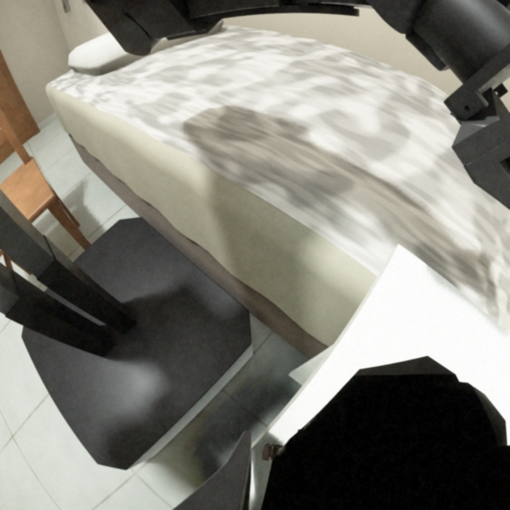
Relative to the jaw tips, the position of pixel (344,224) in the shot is higher.
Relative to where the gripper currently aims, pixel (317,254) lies 6.5 centimetres to the right and 6.6 centimetres up.
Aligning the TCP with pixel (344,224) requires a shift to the right.
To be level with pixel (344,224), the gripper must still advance 22.5 centimetres.
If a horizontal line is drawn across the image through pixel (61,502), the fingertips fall above it.
